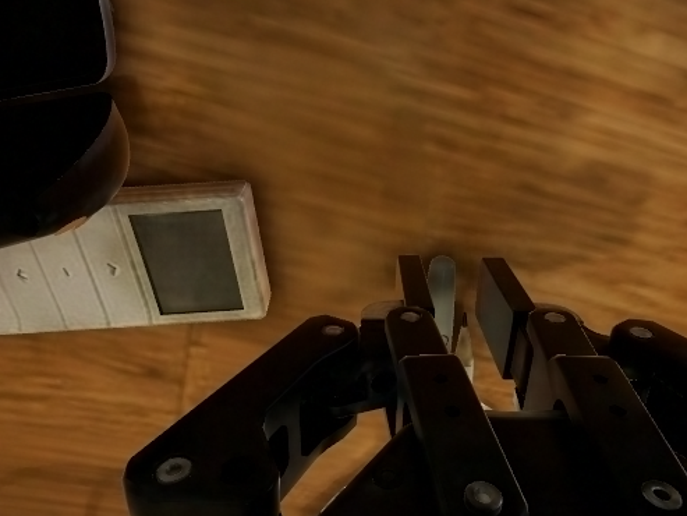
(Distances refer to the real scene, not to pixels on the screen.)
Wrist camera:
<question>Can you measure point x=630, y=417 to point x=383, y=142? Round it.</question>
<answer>10 centimetres</answer>
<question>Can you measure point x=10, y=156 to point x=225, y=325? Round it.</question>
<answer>8 centimetres</answer>
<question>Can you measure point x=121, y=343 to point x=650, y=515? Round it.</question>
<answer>18 centimetres</answer>
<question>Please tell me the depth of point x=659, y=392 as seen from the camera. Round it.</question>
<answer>12 centimetres</answer>
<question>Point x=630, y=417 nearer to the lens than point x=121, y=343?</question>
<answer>Yes</answer>
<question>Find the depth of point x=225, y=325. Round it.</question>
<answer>19 centimetres</answer>
